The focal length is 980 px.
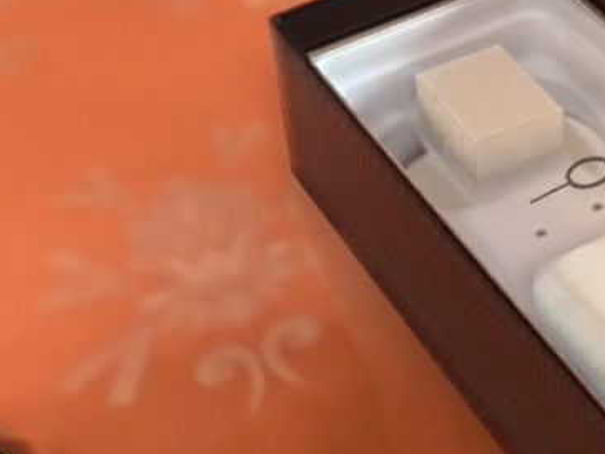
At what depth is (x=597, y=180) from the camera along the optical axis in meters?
0.27

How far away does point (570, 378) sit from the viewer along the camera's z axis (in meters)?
0.19

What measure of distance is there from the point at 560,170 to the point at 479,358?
6.9cm

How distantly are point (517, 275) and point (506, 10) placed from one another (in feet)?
0.32

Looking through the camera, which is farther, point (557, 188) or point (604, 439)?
point (557, 188)

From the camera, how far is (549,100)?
0.881ft

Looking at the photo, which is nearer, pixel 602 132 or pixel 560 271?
pixel 560 271

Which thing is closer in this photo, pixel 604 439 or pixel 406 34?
pixel 604 439

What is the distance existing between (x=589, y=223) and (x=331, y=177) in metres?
0.07

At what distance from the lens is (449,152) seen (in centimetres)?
28.1

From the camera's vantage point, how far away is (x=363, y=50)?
29.4 centimetres

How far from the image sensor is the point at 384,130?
29.2 cm

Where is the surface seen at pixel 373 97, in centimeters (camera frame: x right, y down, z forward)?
(2.1, -3.8, 29.2)

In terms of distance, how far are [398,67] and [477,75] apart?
0.03m

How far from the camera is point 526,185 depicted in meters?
0.27

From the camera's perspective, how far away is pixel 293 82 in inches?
11.00

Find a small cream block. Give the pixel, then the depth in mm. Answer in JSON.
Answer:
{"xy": [522, 122], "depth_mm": 264}

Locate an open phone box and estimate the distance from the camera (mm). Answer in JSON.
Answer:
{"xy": [534, 381], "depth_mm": 210}

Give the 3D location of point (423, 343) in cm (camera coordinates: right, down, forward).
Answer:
(3.4, 3.2, 27.2)
